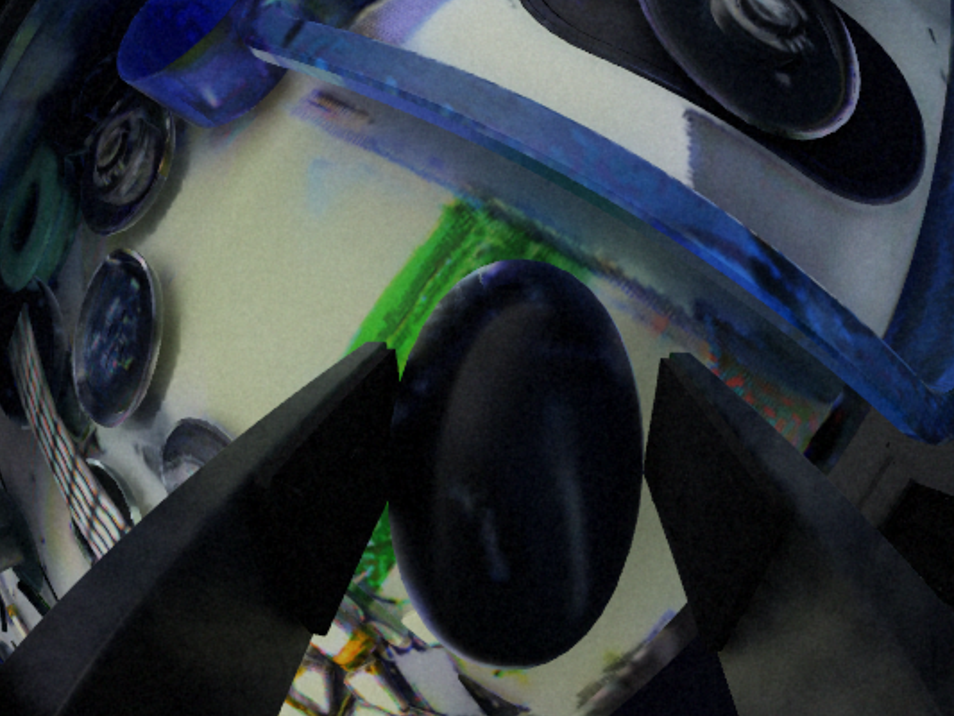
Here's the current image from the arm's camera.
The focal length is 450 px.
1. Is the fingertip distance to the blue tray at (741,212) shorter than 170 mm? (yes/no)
yes
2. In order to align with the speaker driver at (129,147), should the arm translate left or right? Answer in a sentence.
The speaker driver at (129,147) is positioned to the gripper's left.
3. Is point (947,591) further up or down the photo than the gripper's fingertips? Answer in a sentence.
Point (947,591) is further down in the photo.
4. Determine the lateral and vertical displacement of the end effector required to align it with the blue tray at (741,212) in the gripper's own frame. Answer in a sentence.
The sideways and vertical offset from the gripper's axis to the blue tray at (741,212) is 65 mm right and 39 mm up.
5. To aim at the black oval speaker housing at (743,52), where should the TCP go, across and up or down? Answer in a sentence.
In the plane at right angles to the fingers, the tool must move to align with the black oval speaker housing at (743,52) by 69 mm right and 96 mm up.
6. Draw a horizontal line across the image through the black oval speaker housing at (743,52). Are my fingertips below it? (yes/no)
Yes.
